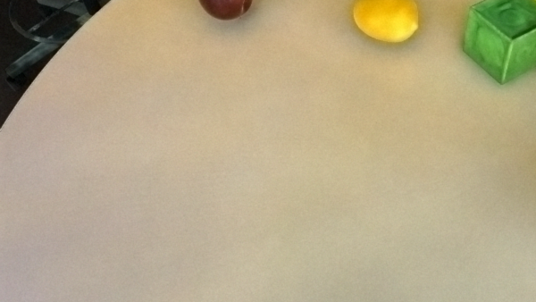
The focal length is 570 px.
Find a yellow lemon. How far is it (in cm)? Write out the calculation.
Location: (381, 12)
Endpoints: (353, 13), (417, 13)
Span in pixels = 417 - 353 = 64 px
Physical span ≈ 5.9 cm
Distance from the camera = focal length * physical span / span in pixels = 570 * 5.9 / 64 = 52.5 cm
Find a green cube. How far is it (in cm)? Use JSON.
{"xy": [498, 25], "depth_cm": 48.1}
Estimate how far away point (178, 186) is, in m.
0.45
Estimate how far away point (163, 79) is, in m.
0.53
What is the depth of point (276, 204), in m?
0.43
